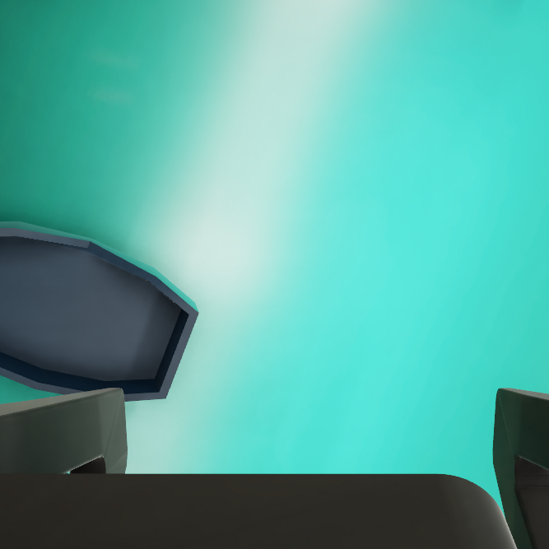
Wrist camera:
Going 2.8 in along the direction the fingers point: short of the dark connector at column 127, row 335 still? No.
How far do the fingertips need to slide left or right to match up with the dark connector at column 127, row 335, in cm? 3.8 to the left
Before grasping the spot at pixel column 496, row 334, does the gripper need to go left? No.
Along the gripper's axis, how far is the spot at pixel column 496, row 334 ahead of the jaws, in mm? 67
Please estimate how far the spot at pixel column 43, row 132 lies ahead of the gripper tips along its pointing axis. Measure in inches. 1.9
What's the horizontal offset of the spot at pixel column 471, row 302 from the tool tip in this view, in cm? 4.1 to the right
